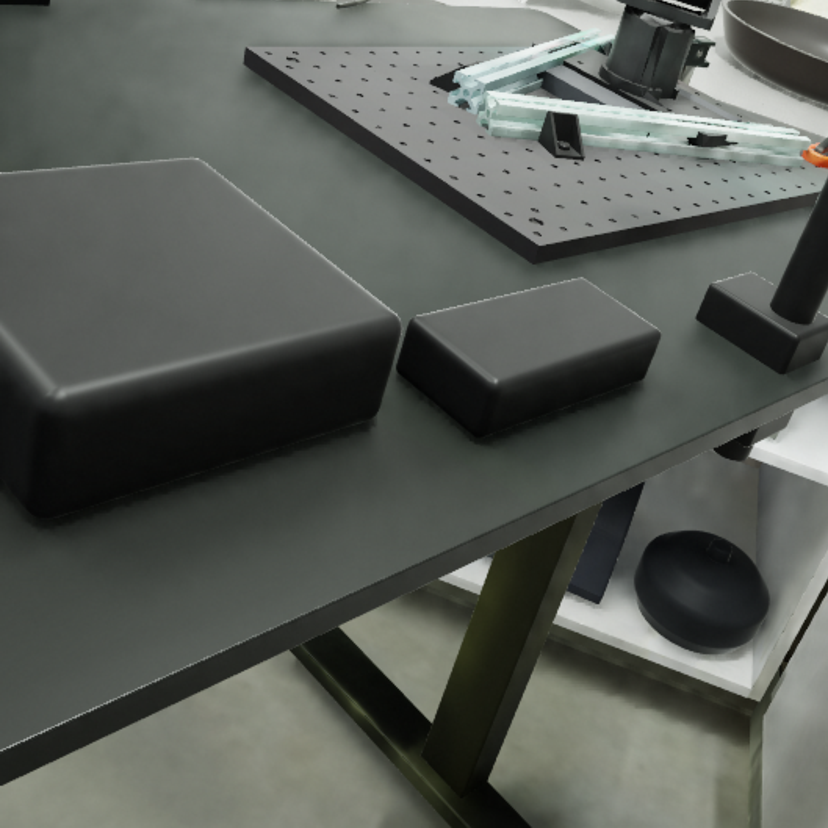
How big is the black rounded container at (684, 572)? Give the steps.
Actual span ≈ 19.9 cm
Opposite edges: (638, 560), (762, 622)
Span in pixels = √((762 - 638)² + (622 - 560)²) = 139 px
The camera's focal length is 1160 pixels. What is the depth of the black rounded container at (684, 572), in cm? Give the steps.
Distance from the camera = focal length × actual span / span in pixels = 1160 × 19.9 / 139 = 166.1 cm
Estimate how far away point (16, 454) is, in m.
0.39
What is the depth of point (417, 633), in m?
1.76
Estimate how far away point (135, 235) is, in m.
0.47
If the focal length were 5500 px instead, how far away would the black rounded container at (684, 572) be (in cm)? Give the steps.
Distance from the camera = focal length × actual span / span in pixels = 5500 × 19.9 / 139 = 787.4 cm
